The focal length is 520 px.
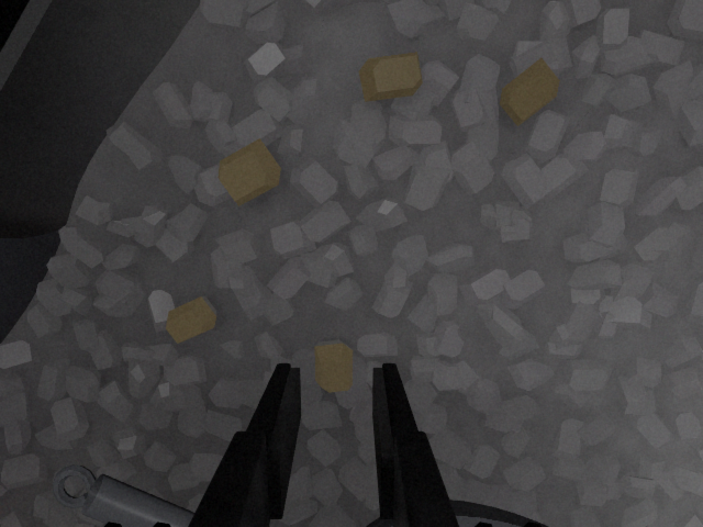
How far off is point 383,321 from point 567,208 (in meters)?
0.072

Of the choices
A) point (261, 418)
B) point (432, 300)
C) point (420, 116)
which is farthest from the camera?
point (432, 300)

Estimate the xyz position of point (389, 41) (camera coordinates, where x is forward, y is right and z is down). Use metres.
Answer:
(0.155, 0.011, -0.066)

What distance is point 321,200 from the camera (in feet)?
0.524

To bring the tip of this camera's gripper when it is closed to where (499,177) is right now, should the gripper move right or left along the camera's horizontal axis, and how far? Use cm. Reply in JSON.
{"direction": "right", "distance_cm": 5.2}

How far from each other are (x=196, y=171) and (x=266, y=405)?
74 millimetres

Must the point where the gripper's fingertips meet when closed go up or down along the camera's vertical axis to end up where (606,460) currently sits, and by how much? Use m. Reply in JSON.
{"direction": "down", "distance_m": 0.030}

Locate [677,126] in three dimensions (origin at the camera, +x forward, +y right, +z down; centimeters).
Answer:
(15.9, 10.0, -4.2)

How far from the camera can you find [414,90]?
5.76 inches

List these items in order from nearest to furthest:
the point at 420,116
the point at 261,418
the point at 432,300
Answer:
the point at 261,418 < the point at 420,116 < the point at 432,300

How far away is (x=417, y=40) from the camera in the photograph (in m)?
0.155

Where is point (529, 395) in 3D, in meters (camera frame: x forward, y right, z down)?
(0.184, 0.063, 0.047)

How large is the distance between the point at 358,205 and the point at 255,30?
0.195 ft

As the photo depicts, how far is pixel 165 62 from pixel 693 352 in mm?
187

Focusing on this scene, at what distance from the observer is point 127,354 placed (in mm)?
181

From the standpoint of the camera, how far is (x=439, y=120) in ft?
0.527

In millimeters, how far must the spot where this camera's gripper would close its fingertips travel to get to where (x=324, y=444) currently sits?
37

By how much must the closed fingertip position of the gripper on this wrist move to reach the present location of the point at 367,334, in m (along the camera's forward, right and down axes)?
(0.019, 0.010, -0.016)

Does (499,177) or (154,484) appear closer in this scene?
(499,177)

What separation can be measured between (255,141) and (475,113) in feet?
0.218

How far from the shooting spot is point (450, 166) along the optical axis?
0.529 ft

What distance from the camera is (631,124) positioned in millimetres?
158

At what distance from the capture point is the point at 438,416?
187mm

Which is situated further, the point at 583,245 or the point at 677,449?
the point at 677,449

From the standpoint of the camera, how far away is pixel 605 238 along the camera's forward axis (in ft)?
0.532

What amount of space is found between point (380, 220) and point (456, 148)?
0.107 ft

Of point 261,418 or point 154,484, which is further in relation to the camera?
point 154,484
